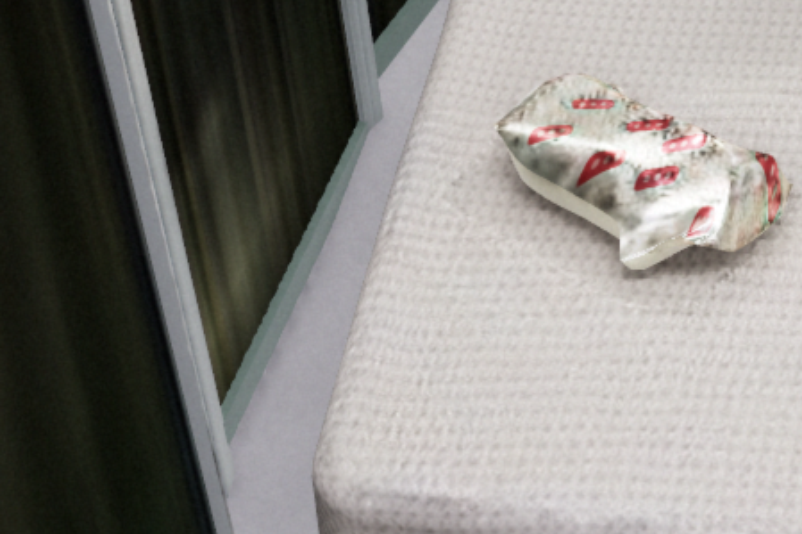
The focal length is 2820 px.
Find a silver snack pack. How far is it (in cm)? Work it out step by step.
Location: (613, 149)
Endpoints: (500, 120), (756, 237)
Span in pixels = sqrt((756 - 500)**2 + (237 - 120)**2) = 281 px
Physical span ~ 15.1 cm
Distance = focal length * physical span / span in pixels = 2820 * 15.1 / 281 = 151.5 cm
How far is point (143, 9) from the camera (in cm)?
204.2
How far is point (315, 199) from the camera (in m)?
2.52
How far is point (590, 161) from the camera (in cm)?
147.2
